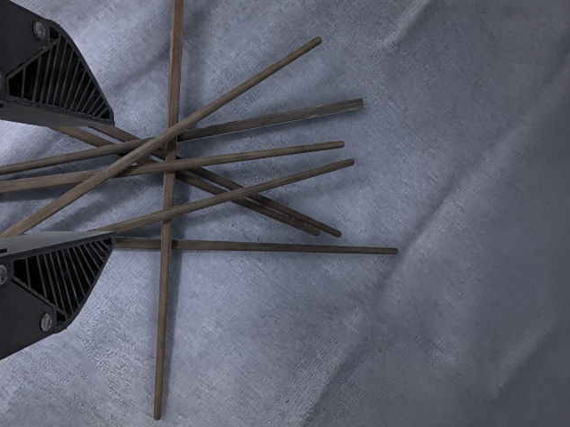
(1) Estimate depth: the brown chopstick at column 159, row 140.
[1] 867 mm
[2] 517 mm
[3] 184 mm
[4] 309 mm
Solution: 4
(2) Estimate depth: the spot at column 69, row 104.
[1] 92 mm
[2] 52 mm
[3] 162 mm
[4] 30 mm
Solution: 3
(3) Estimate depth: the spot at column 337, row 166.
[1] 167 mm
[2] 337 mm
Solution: 2
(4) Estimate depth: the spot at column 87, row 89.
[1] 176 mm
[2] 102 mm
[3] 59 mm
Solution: 1
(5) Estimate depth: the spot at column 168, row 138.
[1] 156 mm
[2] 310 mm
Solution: 2
